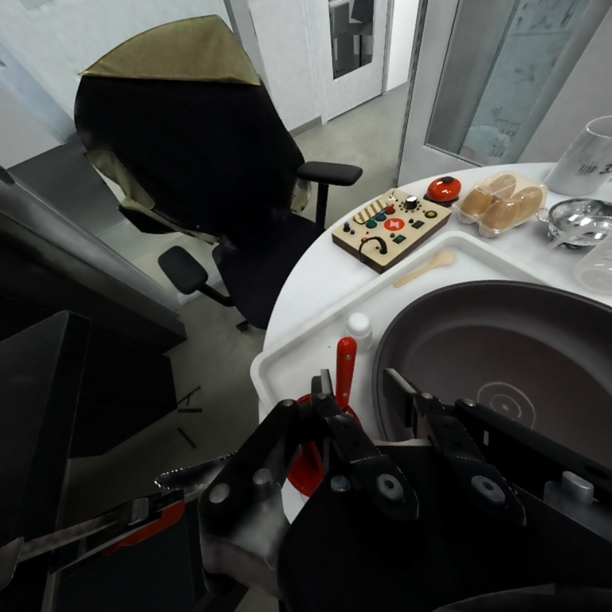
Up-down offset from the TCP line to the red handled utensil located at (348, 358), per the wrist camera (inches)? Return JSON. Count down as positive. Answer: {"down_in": -0.4}
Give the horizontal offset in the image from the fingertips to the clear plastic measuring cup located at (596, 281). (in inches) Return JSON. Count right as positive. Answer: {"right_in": 14.4}
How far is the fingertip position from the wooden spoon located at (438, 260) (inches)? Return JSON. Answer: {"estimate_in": 13.0}
